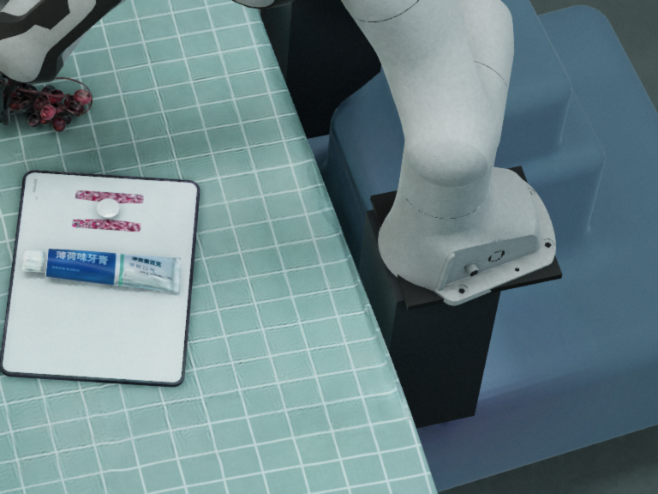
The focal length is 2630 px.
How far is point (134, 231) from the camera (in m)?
3.308
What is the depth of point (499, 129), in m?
2.999
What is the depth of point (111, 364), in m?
3.202
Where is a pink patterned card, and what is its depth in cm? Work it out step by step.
Location: (95, 224)
Opposite edges: (72, 222), (140, 226)
Size in the image = sqrt((140 - 72)**2 + (226 - 222)**2) = 68 px
Physical size ~ 8.6 cm
Depth = focal length * physical size / size in the image = 2630 * 8.6 / 68 = 332.6 cm
